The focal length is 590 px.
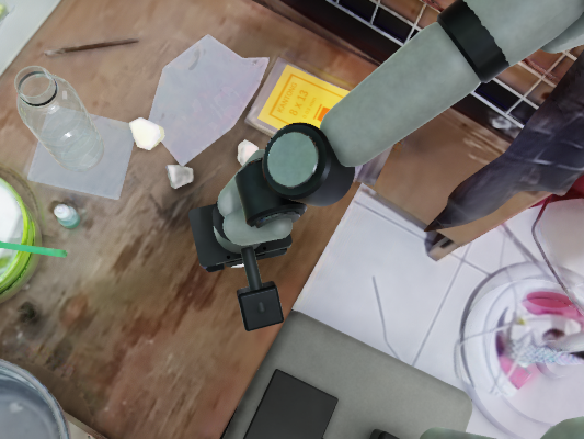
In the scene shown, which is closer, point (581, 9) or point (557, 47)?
point (581, 9)

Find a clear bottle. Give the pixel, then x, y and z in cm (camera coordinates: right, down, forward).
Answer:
(75, 143), at (-25.2, -8.8, 68.1)

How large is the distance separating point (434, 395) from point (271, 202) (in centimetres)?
91.8

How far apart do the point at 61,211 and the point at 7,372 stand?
0.20m

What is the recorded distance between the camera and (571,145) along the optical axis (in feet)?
2.35

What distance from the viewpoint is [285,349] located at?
4.181ft

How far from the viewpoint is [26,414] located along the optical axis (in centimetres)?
62.8

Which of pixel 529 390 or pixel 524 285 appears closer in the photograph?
pixel 529 390

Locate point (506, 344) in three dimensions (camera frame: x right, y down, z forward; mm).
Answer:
(528, 306, 1444)

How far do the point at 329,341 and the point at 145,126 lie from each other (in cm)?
70.1

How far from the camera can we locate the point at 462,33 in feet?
1.37

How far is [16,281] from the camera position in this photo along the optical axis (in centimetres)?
69.4

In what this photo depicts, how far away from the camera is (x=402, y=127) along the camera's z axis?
454mm

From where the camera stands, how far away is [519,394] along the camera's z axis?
4.640 ft

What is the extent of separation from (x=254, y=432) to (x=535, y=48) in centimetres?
100.5

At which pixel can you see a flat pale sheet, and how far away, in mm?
(197, 114), 796 mm

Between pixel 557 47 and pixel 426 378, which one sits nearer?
pixel 557 47

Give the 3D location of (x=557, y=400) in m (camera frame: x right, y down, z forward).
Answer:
(0.639, 0.434, 1.414)

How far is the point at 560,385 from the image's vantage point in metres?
1.42
